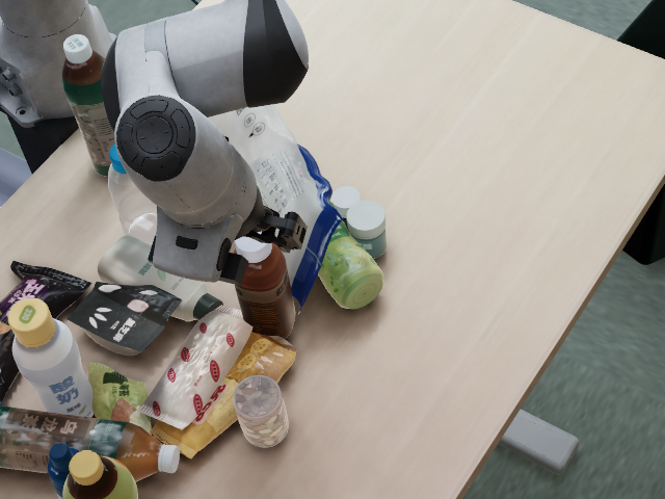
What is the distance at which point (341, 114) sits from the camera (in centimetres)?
174.4

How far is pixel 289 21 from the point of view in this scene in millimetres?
1171

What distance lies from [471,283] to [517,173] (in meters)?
0.18

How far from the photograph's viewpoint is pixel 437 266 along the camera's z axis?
1.59 metres

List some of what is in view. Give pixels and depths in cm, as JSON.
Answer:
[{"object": "white bottle", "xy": [57, 389], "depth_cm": 142.5}, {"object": "white snack packet", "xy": [185, 399], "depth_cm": 146.5}]

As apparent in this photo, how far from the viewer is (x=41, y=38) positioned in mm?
1663

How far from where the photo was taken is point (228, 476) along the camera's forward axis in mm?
1455

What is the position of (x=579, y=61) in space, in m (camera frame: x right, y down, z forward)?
(0.326, -0.248, 1.763)

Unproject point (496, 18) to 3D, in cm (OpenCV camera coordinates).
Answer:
(22.4, -31.6, 182.2)

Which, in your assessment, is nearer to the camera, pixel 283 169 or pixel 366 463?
pixel 366 463

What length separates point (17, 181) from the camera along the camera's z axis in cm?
216.6

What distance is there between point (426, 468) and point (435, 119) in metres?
0.50

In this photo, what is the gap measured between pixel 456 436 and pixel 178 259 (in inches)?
15.87

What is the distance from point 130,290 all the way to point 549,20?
2.262 feet

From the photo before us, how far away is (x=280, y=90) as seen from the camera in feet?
3.85

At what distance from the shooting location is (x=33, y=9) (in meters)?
1.62

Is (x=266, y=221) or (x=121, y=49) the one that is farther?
(x=266, y=221)

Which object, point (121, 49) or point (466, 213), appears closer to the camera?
point (121, 49)
